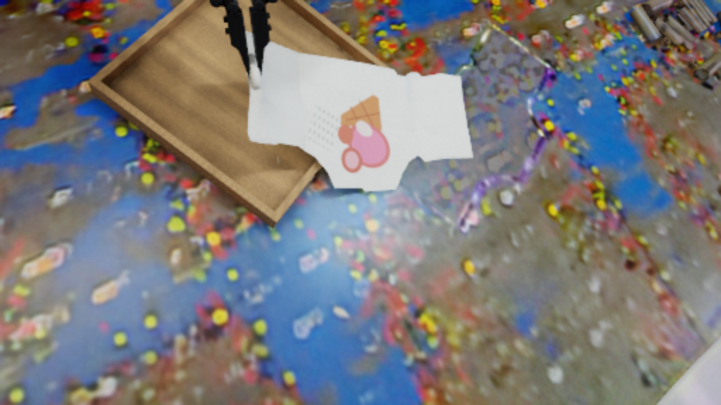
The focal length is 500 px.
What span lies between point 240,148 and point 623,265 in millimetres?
505

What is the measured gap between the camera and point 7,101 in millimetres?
482

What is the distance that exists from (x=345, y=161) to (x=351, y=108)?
62 mm

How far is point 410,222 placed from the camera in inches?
22.55

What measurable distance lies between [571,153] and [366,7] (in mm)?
338

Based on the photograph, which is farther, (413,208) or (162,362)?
(413,208)

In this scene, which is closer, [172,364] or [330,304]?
[172,364]

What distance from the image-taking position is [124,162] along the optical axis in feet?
1.633

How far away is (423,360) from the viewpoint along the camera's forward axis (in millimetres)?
528

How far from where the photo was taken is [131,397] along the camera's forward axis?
1.438 ft

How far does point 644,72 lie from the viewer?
774 mm

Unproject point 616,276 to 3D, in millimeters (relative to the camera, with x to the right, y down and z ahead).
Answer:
(328, 95, 638)

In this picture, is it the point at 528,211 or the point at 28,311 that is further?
the point at 528,211

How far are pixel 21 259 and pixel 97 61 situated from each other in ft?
0.706

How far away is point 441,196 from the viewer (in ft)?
1.956

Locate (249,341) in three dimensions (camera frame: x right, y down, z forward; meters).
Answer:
(-0.107, 0.135, 0.482)

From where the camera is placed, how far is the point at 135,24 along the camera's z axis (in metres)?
0.546
